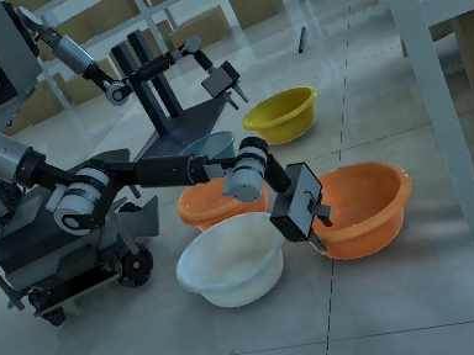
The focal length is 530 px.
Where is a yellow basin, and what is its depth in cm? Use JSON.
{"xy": [282, 112], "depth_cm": 211.3}
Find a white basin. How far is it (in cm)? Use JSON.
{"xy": [252, 242], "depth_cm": 142.1}
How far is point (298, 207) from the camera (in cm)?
104.6
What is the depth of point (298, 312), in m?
1.160
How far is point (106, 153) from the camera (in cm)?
179.7
